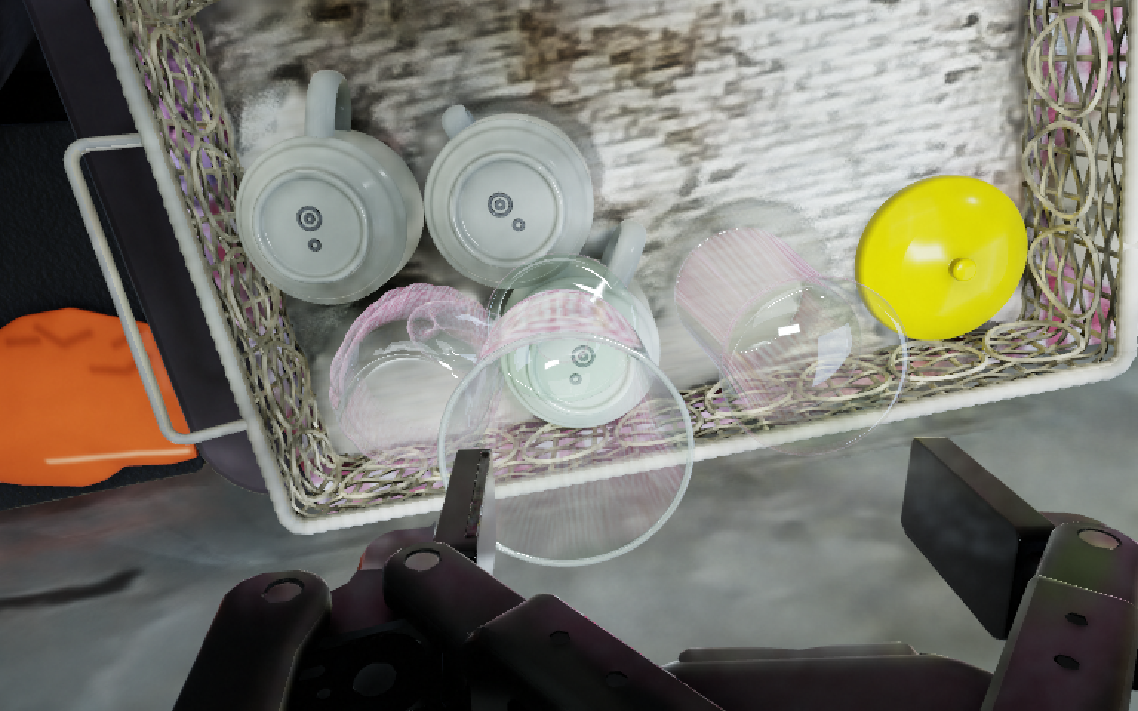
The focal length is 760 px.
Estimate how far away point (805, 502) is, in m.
0.353
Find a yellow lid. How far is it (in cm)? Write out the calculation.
Location: (916, 239)
Opposite edges: (892, 195), (998, 311)
Span in the image = sqrt((998 - 892)**2 + (311 - 195)**2) = 157 px
Actual span ~ 8.5 cm
Distance = focal length * actual span / span in the image = 760 * 8.5 / 157 = 41.1 cm
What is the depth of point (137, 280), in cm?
40.6
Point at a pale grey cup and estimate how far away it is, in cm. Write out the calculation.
Location: (343, 221)
Opposite edges: (246, 252), (391, 149)
Span in the image = sqrt((391 - 246)**2 + (252 - 149)**2) = 178 px
Actual span ~ 8.4 cm
Distance = focal length * actual span / span in the image = 760 * 8.4 / 178 = 35.9 cm
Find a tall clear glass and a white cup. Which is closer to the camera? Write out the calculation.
Tall clear glass: at (760, 338), depth ~ 28.4 cm
White cup: at (495, 218), depth ~ 33.7 cm
Depths: 28.4 < 33.7
Closer to the camera: tall clear glass
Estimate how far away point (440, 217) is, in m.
0.341
